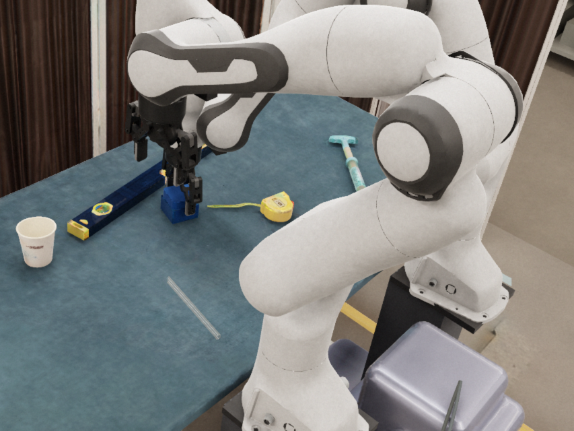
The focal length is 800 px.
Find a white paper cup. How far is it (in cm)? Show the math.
Location: (40, 240)
Opposite edges: (36, 216), (36, 267)
Size in the image = 267 − 216 = 51 px
Real size ≈ 9.8 cm
Distance from the camera = focal length × real size / size in the image = 800 × 9.8 / 51 = 153.7 cm
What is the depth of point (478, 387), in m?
1.415
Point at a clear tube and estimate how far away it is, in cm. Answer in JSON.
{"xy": [192, 306], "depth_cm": 150.7}
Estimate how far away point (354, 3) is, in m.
1.405
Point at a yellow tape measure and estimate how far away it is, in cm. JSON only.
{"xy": [270, 208], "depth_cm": 175.1}
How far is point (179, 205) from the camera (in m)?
1.692
